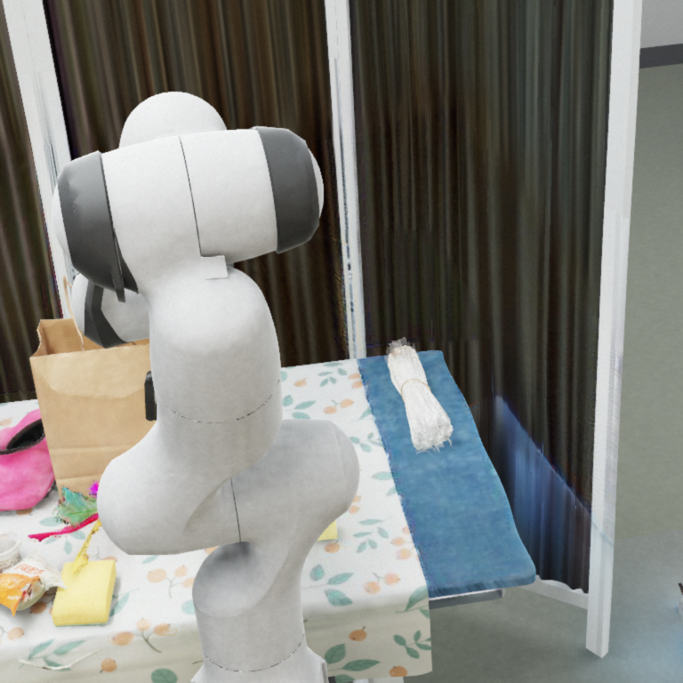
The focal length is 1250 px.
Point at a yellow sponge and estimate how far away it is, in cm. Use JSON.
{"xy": [68, 606], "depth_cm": 156.0}
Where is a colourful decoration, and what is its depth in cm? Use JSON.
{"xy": [78, 506], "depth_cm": 165.4}
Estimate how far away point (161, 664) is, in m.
1.573
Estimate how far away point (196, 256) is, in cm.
99.1
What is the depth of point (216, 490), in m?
1.126
